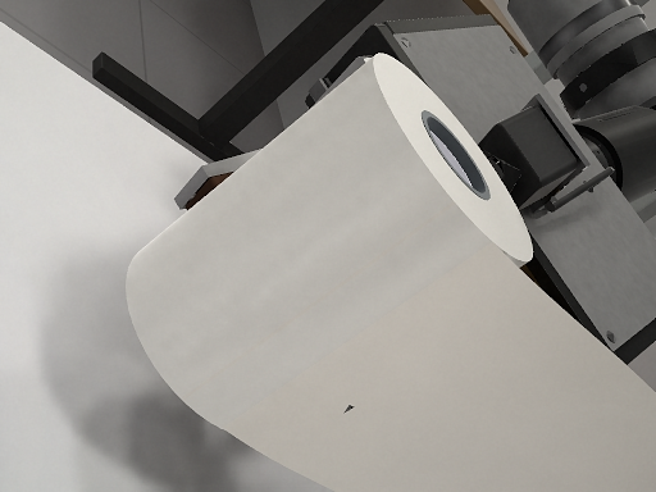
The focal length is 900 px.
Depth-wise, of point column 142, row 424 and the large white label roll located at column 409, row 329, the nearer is the large white label roll located at column 409, row 329.
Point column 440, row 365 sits 22.2 centimetres from the camera.
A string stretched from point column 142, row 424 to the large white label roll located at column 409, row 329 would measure 9.7 centimetres.
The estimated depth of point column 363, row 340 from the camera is 21.4 centimetres.
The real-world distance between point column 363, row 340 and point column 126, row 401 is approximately 9.0 centimetres.
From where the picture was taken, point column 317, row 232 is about 20.3 centimetres away.
